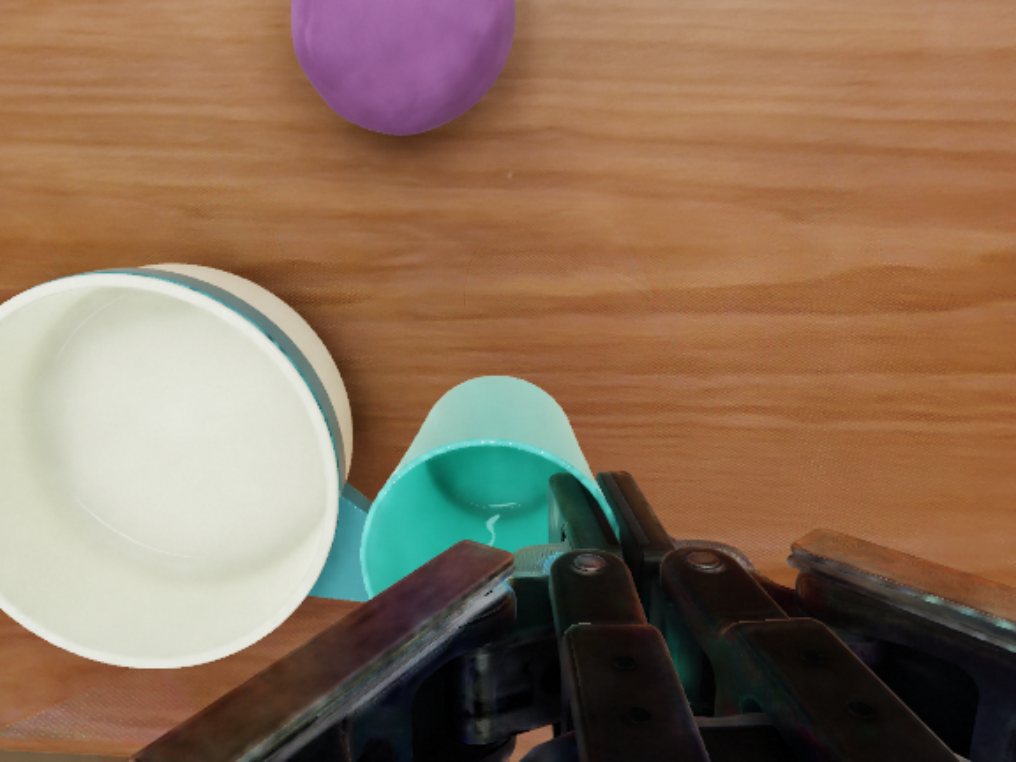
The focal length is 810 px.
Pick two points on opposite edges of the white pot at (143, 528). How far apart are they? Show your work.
Physical size: about 12.5 cm
Opposite edges: (61, 277), (212, 661)
Size in pixels = sqrt((212 - 61)^2 + (661 - 277)^2) = 413 px
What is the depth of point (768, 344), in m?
0.275
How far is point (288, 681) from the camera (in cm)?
9.0
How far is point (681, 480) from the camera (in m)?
0.290
